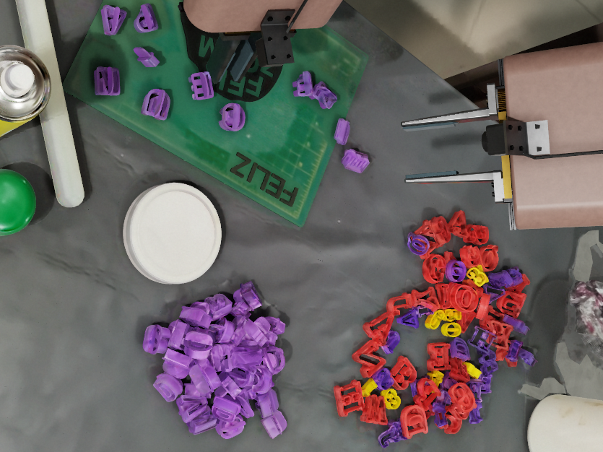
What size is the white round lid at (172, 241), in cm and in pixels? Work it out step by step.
Actual size ≈ 10.0 cm
Edges: (172, 182), (172, 283)
Apparent size = 283 - 182 = 101 px
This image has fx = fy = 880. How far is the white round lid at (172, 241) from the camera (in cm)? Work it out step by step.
Distance from the camera = focal length * actual size / apparent size = 880 * 10.0 / 101 = 87.1 cm
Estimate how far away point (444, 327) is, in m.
1.05
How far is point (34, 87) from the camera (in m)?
0.65
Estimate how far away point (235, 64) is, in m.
0.85
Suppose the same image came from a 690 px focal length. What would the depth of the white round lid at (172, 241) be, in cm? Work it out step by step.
Distance from the camera = focal length * actual size / apparent size = 690 * 10.0 / 101 = 68.3 cm
